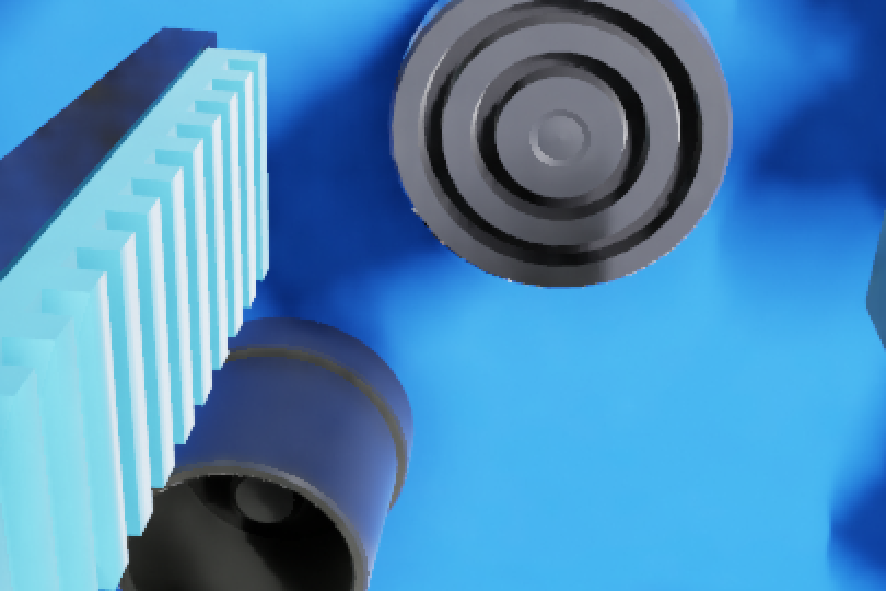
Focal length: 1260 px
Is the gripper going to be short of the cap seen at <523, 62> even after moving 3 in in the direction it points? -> No.
